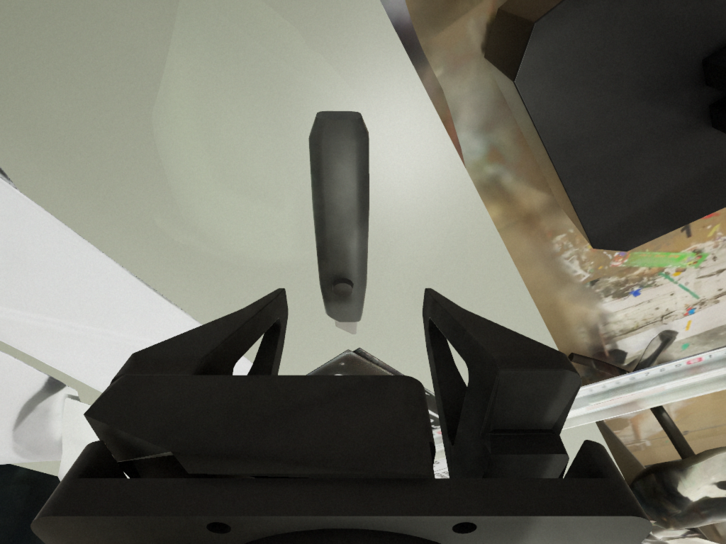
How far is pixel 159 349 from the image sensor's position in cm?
8.7

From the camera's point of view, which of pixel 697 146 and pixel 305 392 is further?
pixel 697 146

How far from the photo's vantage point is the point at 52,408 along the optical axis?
0.312 metres

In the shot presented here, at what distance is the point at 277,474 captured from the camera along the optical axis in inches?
2.35

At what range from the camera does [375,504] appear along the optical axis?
0.186 ft

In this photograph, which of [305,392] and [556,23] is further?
[556,23]

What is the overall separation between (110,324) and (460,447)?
0.241 m

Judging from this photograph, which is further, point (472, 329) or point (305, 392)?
point (472, 329)

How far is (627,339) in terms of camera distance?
1.524 metres

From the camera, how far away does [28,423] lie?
31.8 cm

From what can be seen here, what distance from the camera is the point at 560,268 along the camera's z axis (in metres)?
1.255

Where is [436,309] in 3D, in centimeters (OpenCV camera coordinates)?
(2.8, 1.4, 13.3)

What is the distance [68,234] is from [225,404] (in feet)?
0.591

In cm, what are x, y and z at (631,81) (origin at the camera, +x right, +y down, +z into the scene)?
(47.4, -33.6, 62.4)

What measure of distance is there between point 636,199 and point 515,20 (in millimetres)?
463

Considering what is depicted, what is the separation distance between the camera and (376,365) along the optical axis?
26.3cm

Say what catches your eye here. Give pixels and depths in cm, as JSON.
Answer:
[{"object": "long silver metal ruler", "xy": [604, 401], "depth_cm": 28.0}]

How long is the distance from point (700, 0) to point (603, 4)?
0.148 m
